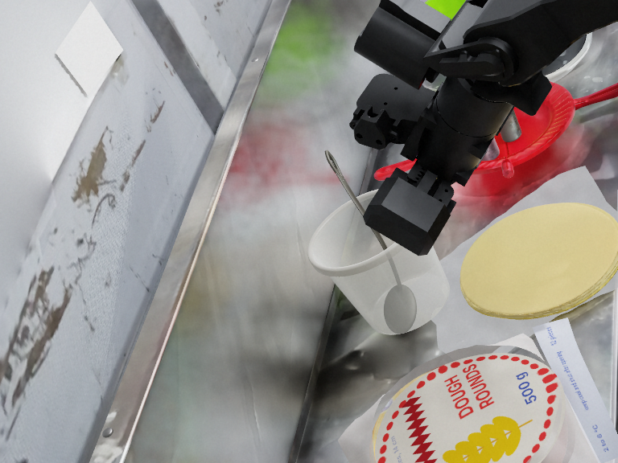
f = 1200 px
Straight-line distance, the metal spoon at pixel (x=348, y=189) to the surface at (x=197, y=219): twenty-seven centimetres.
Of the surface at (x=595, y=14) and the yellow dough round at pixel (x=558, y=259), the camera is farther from the yellow dough round at pixel (x=558, y=259).
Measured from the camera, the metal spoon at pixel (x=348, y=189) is one hundred nineteen centimetres away.
